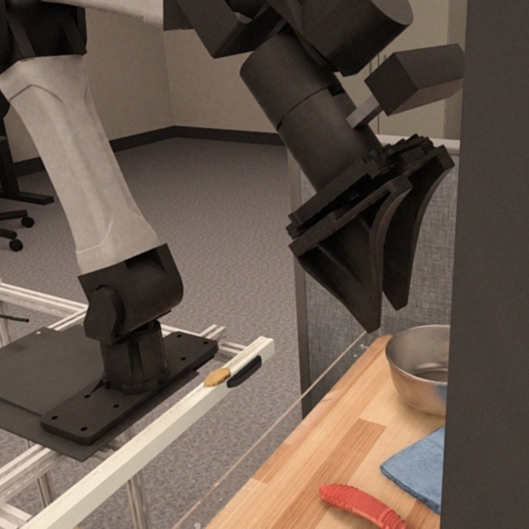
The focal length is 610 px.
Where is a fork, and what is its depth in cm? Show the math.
Location: (366, 507)
Edges: (321, 486), (408, 526)
Size in the image = sqrt((408 - 321)**2 + (526 - 486)**2) = 96 px
Real size ~ 8.1 cm
Depth = focal length * real size / size in the image = 610 * 8.1 / 96 = 51.5 cm
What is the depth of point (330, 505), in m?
0.502
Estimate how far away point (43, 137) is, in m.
0.562
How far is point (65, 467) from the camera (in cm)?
143.9
